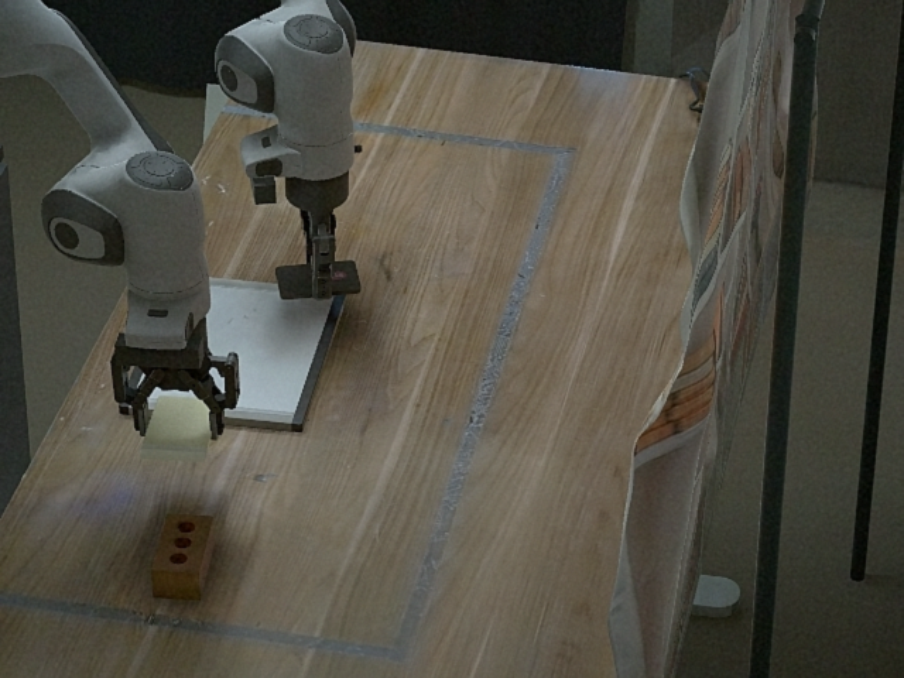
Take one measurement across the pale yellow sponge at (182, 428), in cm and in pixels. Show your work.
True span ≈ 6.8 cm
Edge pixels: (148, 426), (210, 430)
Apparent span = sqrt((210 - 148)^2 + (430 - 426)^2) = 62 px
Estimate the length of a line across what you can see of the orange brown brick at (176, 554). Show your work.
True span ≈ 6.2 cm
Edge pixels: (156, 550), (210, 563)
Apparent span = sqrt((210 - 156)^2 + (563 - 550)^2) = 56 px
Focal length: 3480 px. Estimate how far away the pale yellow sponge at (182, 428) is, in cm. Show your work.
Distance = focal length * true span / apparent span = 3480 * 6.8 / 62 = 381.7 cm
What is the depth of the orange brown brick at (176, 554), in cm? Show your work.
Distance = focal length * true span / apparent span = 3480 * 6.2 / 56 = 385.3 cm
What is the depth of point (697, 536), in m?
3.953
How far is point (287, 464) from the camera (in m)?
3.937
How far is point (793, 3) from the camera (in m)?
4.481
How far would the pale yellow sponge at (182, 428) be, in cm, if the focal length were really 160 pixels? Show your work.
Distance = focal length * true span / apparent span = 160 * 6.8 / 62 = 17.5 cm
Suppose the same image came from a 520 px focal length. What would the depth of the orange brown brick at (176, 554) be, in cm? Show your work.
Distance = focal length * true span / apparent span = 520 * 6.2 / 56 = 57.6 cm
